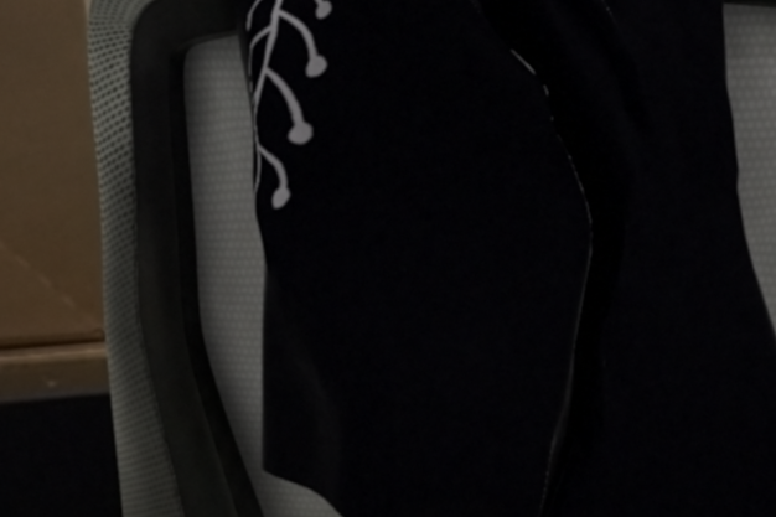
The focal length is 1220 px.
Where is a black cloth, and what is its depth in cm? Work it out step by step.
Pixel: (565, 356)
Endpoints: (261, 329), (765, 300)
Size in the image = √((765 − 261)² + (329 − 300)²) = 505 px
Physical size ≈ 20.0 cm
Distance = focal length × physical size ÷ size in the image = 1220 × 20.0 ÷ 505 = 48.3 cm
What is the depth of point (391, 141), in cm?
47.7
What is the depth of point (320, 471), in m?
0.46
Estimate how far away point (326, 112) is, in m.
0.49
